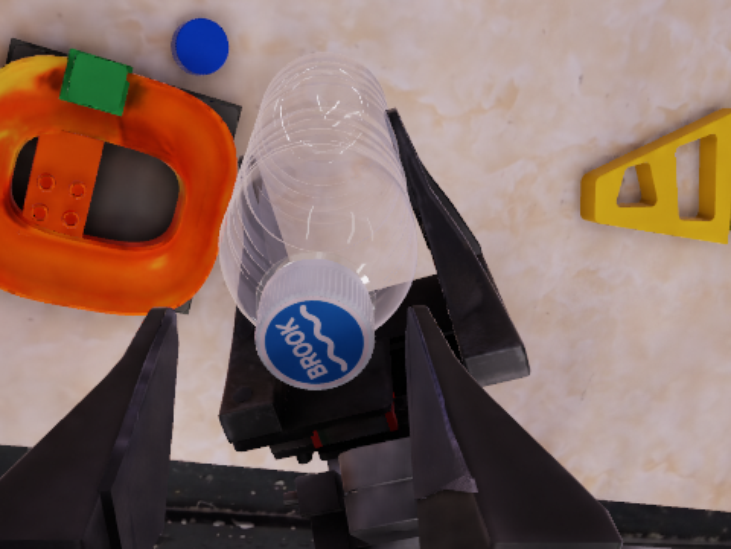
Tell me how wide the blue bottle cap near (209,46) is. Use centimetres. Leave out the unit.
3.1

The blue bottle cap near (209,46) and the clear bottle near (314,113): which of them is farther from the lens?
blue bottle cap

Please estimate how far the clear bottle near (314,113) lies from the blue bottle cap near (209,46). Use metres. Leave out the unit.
0.171

